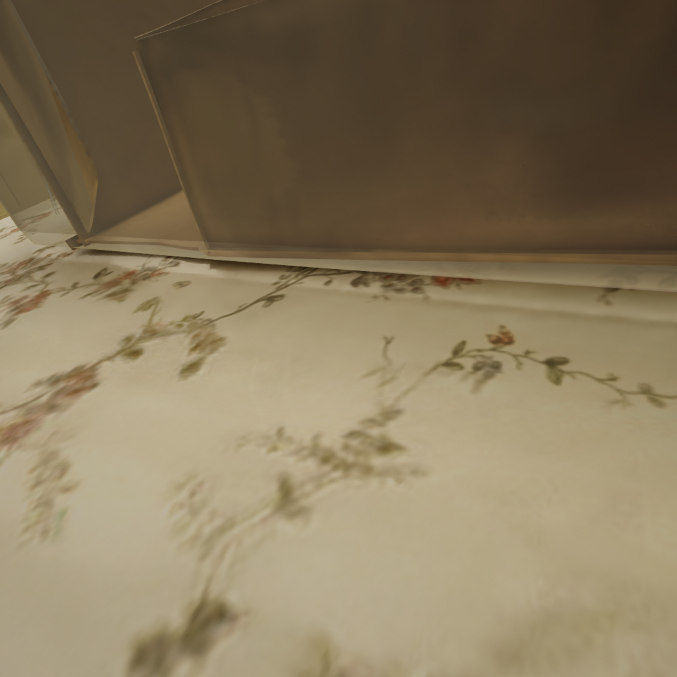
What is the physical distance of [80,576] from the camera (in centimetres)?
11.9

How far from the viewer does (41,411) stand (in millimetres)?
183

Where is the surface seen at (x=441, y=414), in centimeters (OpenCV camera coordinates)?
(2.6, 1.9, 13.4)

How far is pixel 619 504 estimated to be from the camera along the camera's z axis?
0.101 meters

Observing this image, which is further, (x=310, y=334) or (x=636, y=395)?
(x=310, y=334)

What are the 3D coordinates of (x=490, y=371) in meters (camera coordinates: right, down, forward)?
(0.041, 0.009, 0.143)

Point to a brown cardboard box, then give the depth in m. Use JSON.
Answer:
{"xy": [84, 166], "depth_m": 0.252}

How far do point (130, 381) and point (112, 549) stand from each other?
0.073 meters

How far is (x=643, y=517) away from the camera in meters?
0.098

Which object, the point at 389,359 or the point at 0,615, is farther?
the point at 389,359

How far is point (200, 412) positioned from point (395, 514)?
73 mm

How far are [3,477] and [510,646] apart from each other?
5.77 inches

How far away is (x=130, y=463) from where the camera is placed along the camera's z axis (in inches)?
5.82

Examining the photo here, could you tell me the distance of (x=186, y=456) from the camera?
0.474 feet

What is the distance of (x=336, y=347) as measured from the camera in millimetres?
171

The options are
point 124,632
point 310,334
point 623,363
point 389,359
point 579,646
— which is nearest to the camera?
point 579,646

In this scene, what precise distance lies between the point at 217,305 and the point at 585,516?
16.0 centimetres

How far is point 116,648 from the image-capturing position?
102mm
